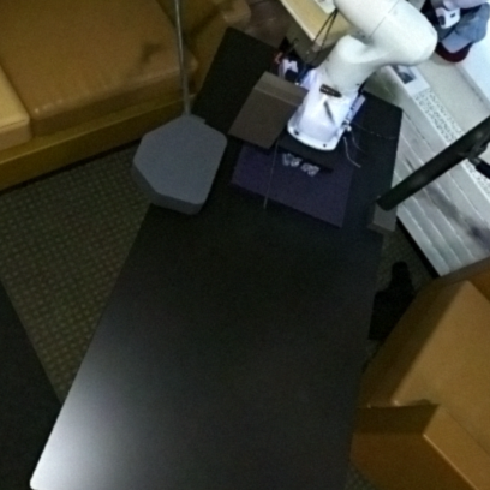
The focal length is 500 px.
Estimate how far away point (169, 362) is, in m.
1.031
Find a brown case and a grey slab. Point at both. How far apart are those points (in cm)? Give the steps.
Brown case: at (264, 117), depth: about 113.4 cm
Grey slab: at (167, 179), depth: about 108.4 cm
Difference across the image: about 25.4 cm
Depth difference = 113.4 - 108.4 = 5.0 cm
Straight-line distance = sqrt(difference across the image^2 + depth difference^2) = sqrt(25.4^2 + 5.0^2) = 25.9 cm
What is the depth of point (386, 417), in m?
1.451
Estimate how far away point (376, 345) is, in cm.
205.3
